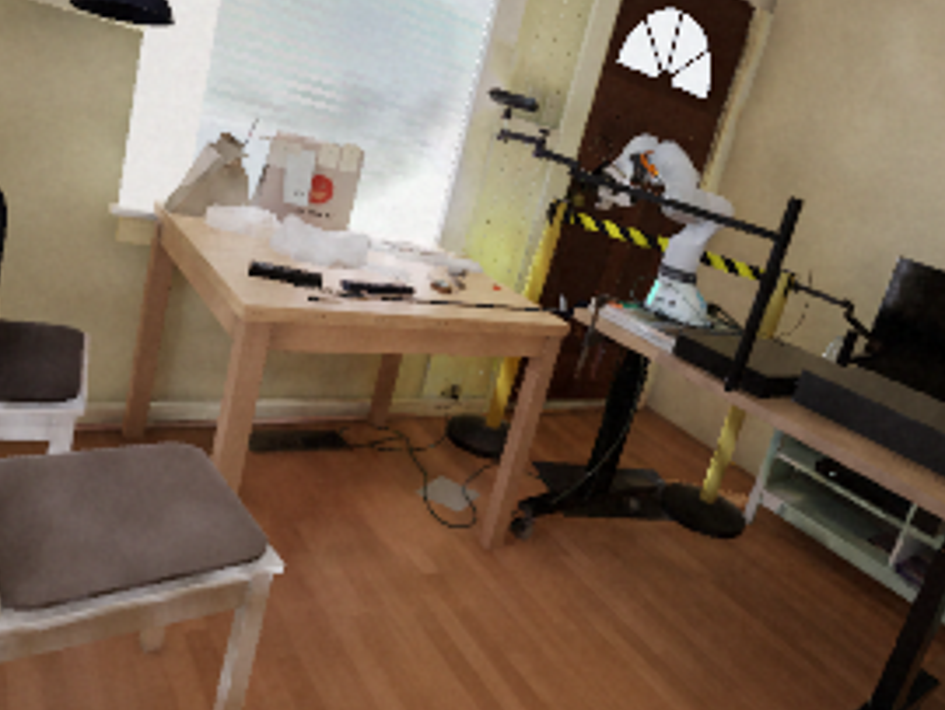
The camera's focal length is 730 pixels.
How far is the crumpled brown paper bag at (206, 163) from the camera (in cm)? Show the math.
Actual size ≈ 18.5 cm
Edge pixels: (206, 139), (206, 206)
Size in pixels = 206 - 139 = 67 px
Depth = focal length × actual size / size in pixels = 730 × 18.5 / 67 = 201.6 cm
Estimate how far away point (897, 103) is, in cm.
301.9
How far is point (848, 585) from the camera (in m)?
2.679
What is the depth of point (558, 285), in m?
3.310
